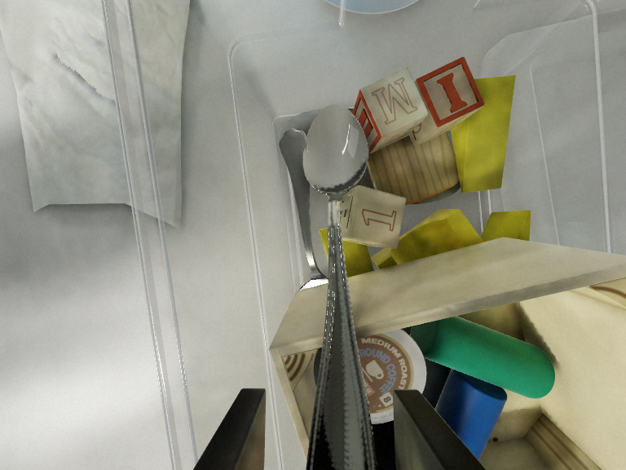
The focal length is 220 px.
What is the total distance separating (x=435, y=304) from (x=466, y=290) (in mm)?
14

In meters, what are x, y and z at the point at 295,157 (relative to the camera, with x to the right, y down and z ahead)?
(-0.012, -0.054, 0.155)

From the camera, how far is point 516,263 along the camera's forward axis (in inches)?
3.73

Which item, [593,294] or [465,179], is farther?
[465,179]

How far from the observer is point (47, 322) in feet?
0.582

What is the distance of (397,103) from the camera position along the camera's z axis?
12.5cm

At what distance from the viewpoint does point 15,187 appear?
0.173 m

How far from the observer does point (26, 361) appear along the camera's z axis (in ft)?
0.588

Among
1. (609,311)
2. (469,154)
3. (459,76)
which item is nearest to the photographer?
(609,311)

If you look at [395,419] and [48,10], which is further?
[48,10]

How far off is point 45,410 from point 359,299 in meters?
0.275

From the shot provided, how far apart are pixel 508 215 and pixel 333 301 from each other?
0.461ft

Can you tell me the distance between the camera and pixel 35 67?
0.539 ft

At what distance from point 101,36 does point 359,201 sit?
0.225 meters

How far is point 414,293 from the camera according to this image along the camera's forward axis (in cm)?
9.5

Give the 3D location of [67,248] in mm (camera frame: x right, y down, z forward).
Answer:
(-193, 11, 174)

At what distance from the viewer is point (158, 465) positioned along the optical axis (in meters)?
0.182
